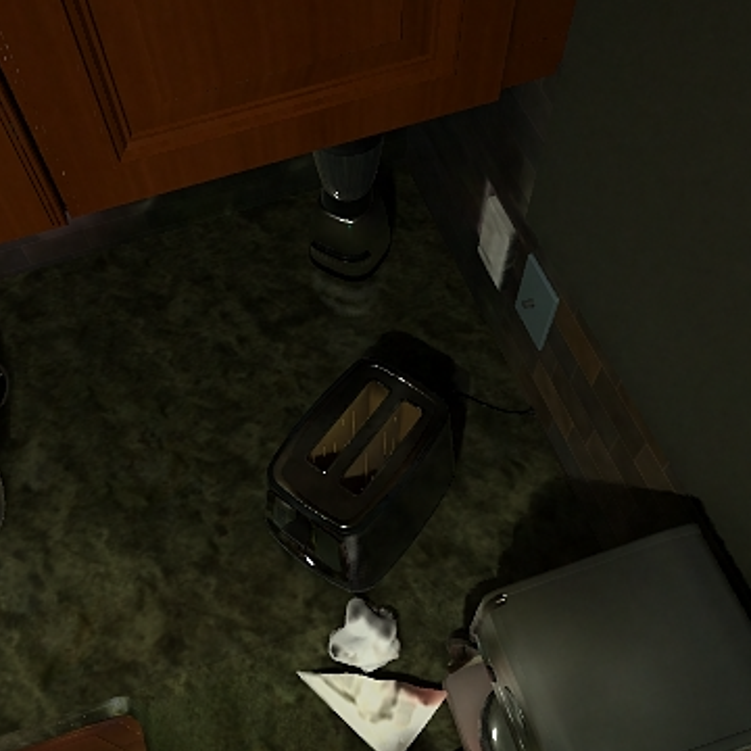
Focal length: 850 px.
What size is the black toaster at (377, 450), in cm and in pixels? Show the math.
Real size ≈ 28.1 cm
Endpoints: (299, 560), (424, 386)
Apparent size = √((424 − 299)² + (560 − 386)²) = 214 px
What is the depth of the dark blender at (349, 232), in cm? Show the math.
Real size ≈ 12.9 cm
Endpoints: (308, 232), (390, 232)
Apparent size = 390 − 308 = 82 px
Depth = focal length × real size / apparent size = 850 × 12.9 / 82 = 133.7 cm
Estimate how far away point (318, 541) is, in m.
1.03
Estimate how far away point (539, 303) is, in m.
1.06
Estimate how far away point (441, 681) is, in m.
1.04
